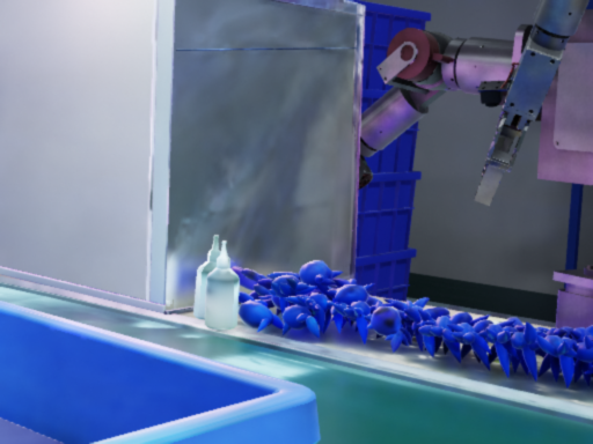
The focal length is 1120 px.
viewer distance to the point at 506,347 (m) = 1.1
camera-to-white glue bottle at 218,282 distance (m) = 1.2
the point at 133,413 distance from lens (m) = 0.7
